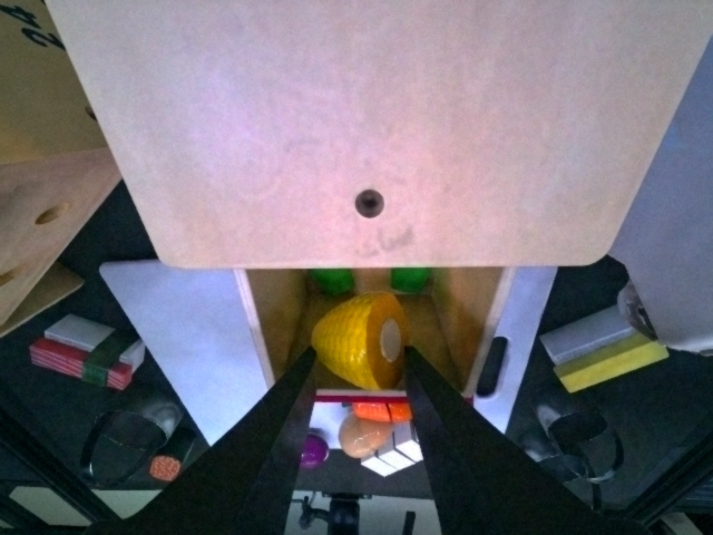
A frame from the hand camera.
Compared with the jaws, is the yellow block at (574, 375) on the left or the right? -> right
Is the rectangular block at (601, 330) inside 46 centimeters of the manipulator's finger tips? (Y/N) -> Y
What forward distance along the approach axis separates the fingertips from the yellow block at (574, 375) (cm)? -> approximately 5.9 centimeters
